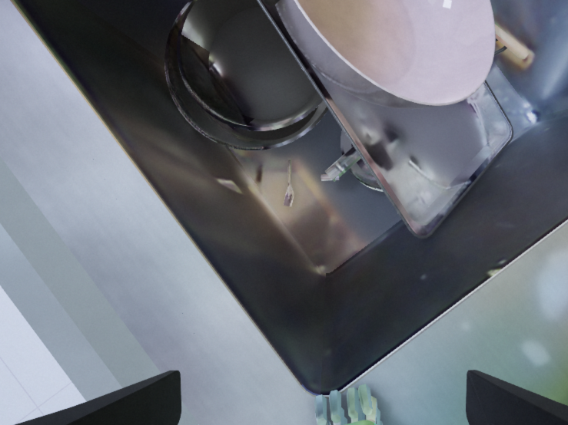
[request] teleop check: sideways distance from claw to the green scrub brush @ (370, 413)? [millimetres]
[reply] right by 30 millimetres
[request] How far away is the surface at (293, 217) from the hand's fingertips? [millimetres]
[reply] 448 millimetres
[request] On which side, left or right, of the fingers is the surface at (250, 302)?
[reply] left
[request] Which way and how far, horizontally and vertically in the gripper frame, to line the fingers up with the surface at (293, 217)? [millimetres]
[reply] left by 57 millimetres; down by 25 millimetres
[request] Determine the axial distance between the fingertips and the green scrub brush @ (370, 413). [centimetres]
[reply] 12.4 centimetres
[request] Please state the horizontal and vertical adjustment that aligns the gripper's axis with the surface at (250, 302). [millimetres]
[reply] left by 61 millimetres; down by 45 millimetres
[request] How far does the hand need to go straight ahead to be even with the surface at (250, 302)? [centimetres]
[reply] 16.6 centimetres
